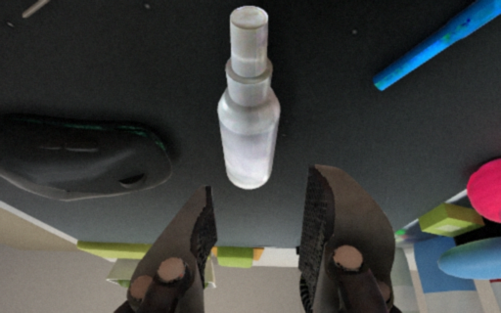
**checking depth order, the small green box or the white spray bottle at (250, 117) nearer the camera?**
the white spray bottle

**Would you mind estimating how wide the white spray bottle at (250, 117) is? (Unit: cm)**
2.6 cm

